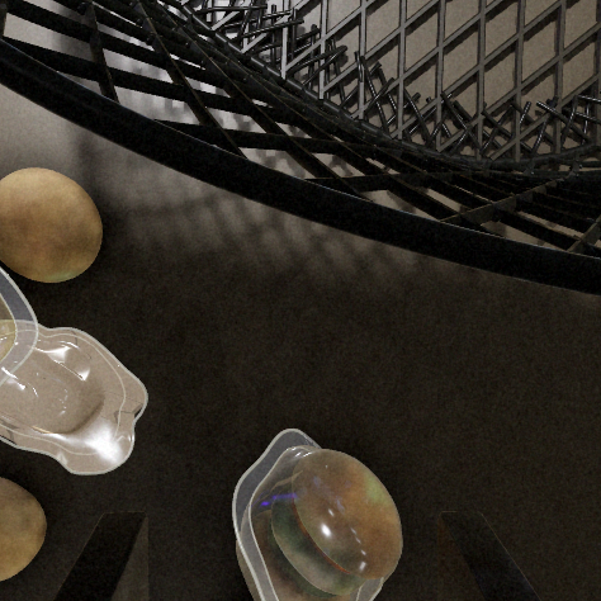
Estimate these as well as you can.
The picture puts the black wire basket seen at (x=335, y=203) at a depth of 0.059 metres.
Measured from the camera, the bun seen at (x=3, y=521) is 0.155 metres away.
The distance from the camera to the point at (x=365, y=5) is 0.154 metres.
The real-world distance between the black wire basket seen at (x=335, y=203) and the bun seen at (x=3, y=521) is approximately 0.127 metres.
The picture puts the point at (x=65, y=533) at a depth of 0.166 metres.
